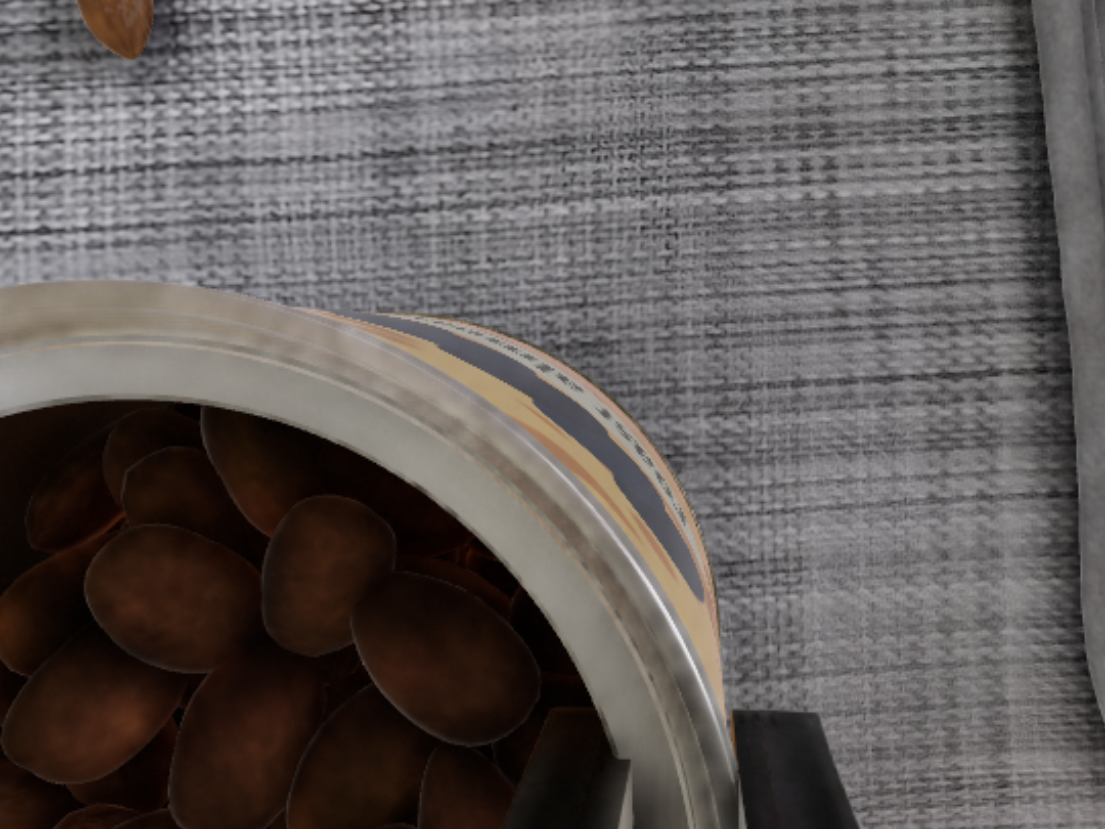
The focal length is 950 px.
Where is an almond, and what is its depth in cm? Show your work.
Position in the image: (267, 684)
Edge pixels: (184, 713), (298, 764)
Span in the image = sqrt((298 - 184)^2 + (764 - 713)^2) = 125 px
Actual span: about 1.2 cm
Depth = focal length * actual span / span in the image = 950 * 1.2 / 125 = 9.1 cm
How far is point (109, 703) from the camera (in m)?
0.087
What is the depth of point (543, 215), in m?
0.165
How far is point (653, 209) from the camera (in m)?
0.164
